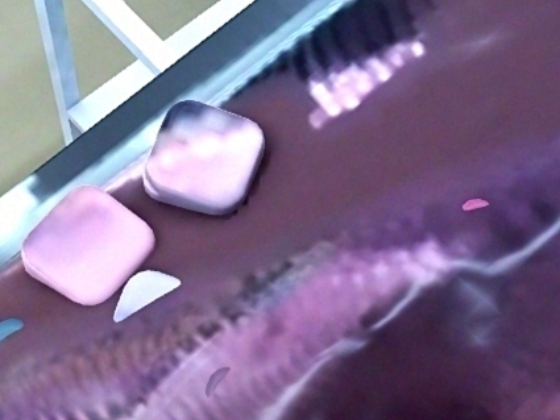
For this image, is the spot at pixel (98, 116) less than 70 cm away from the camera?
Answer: no
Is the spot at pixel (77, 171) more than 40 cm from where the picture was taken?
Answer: yes
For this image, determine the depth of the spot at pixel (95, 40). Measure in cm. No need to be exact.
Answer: ~178 cm
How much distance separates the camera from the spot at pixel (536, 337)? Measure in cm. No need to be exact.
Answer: ~72 cm
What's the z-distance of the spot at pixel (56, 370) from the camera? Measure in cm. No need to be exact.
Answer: ~76 cm
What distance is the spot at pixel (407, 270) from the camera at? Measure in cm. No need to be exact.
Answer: ~75 cm
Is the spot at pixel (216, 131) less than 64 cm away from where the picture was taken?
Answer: no
